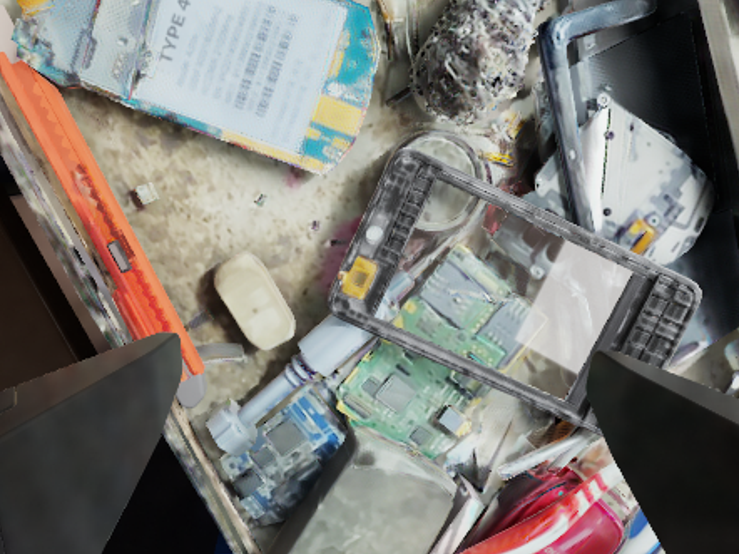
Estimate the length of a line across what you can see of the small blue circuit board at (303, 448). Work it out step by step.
Actual span ≈ 4.9 cm
Edge pixels: (239, 499), (339, 421)
Span in pixels = sqrt((339 - 239)^2 + (499 - 421)^2) = 127 px
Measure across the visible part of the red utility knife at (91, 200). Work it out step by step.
Actual span ≈ 1.3 cm
Edge pixels: (75, 209), (111, 190)
Span in pixels = sqrt((111 - 75)^2 + (209 - 190)^2) = 41 px
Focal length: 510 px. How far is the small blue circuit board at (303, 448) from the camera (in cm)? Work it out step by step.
Distance from the camera = focal length * actual span / span in pixels = 510 * 4.9 / 127 = 19.7 cm
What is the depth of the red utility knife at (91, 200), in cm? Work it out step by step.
Distance from the camera = focal length * actual span / span in pixels = 510 * 1.3 / 41 = 16.2 cm
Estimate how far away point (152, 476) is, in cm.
47.1
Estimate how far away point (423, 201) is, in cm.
17.6
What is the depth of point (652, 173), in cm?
18.4
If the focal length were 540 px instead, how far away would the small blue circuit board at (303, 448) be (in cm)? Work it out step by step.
Distance from the camera = focal length * actual span / span in pixels = 540 * 4.9 / 127 = 20.8 cm
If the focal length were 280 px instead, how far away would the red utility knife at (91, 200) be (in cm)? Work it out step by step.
Distance from the camera = focal length * actual span / span in pixels = 280 * 1.3 / 41 = 8.9 cm
